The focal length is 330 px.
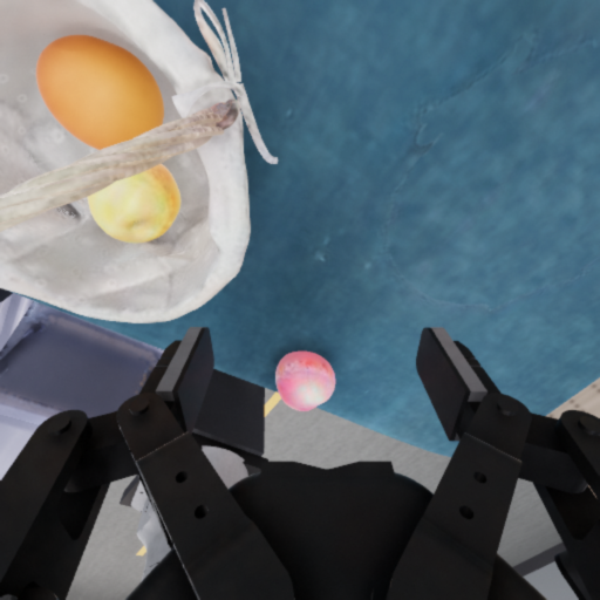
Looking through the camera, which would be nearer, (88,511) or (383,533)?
(383,533)

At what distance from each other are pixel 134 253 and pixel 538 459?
0.999 feet

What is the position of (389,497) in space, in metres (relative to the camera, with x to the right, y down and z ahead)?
(0.019, 0.042, 0.070)

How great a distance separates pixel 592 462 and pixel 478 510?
0.037 m

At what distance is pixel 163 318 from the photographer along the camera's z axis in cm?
26.8

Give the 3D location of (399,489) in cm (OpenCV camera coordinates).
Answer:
(2.2, 4.1, 7.2)

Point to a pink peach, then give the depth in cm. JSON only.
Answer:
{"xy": [293, 375], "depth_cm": 38.9}

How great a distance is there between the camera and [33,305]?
1.791 ft

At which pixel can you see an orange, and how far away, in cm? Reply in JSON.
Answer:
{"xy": [99, 69], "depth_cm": 20.5}

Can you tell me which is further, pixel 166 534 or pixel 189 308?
pixel 189 308

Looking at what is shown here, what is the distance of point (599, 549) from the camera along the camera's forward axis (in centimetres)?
7.2

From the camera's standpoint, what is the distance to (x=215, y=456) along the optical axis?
0.503m

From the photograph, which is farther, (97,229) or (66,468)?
(97,229)

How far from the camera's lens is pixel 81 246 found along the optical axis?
0.277 metres

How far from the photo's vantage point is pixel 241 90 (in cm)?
19.7

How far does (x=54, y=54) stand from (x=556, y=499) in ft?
1.057

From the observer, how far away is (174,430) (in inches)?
3.30

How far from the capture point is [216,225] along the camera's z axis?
233 millimetres

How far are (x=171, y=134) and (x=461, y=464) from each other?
0.525ft
